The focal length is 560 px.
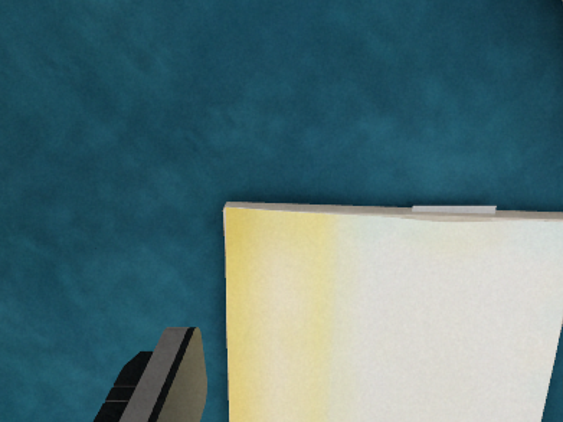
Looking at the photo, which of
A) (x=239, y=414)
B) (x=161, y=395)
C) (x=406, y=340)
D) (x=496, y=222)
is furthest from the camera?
(x=239, y=414)

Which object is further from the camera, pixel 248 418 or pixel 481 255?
pixel 248 418

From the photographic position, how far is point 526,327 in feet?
0.776

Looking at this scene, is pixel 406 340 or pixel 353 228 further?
pixel 406 340

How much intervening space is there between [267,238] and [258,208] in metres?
0.013

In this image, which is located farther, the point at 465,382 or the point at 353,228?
the point at 465,382

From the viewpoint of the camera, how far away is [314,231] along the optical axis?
0.226 meters

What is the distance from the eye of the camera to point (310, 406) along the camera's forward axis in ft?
0.871

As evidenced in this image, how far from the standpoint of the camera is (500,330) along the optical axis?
238 millimetres

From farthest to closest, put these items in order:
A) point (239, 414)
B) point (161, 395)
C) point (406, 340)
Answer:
1. point (239, 414)
2. point (406, 340)
3. point (161, 395)

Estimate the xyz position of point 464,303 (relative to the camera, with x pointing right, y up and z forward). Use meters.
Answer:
(0.079, -0.040, 0.233)

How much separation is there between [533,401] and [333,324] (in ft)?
0.344

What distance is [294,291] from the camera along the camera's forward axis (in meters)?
0.239

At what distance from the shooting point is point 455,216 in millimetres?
219

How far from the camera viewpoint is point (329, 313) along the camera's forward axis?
242 mm

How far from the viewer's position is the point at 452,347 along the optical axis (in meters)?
0.243

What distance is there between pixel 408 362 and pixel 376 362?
14 mm

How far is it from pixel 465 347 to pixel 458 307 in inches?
0.88

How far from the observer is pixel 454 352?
0.244 m

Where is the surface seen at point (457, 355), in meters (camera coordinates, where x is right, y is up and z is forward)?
(0.079, -0.065, 0.245)

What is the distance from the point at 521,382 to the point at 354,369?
78mm

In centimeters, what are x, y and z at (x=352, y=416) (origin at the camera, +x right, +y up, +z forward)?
(3.4, -9.8, 26.5)
